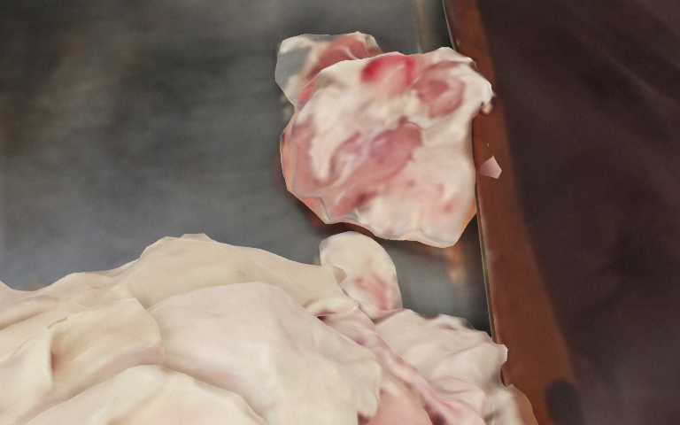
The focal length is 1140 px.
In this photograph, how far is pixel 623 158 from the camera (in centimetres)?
45.7

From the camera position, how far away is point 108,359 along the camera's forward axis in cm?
32.7

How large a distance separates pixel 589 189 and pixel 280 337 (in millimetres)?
169

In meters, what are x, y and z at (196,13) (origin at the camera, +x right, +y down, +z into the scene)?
(-0.075, -0.104, 0.595)

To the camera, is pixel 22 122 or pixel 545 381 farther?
pixel 22 122

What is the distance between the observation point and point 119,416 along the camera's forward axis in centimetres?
31.3

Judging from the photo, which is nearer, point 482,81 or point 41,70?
point 482,81

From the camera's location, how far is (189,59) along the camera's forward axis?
57.4cm

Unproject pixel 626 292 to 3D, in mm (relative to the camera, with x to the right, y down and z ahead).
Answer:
(106, 30, 422)

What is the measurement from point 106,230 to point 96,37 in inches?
5.03

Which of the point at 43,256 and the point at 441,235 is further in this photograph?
the point at 43,256

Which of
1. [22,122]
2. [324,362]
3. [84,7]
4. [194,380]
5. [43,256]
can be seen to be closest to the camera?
[194,380]

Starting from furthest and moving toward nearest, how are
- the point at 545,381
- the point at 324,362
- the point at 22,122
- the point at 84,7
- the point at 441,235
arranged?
the point at 84,7
the point at 22,122
the point at 441,235
the point at 545,381
the point at 324,362

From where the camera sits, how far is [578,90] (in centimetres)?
48.6

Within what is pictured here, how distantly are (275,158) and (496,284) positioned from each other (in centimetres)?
14.0

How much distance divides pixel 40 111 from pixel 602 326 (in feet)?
0.994

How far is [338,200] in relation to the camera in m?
0.486

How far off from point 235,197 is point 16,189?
0.107 metres

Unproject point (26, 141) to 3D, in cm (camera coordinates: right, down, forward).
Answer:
(-15.4, -3.5, 55.6)

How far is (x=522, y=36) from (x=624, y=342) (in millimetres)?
160

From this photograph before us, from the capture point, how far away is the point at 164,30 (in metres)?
0.590

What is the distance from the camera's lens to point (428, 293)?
0.476 m

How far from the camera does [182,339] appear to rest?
1.097ft
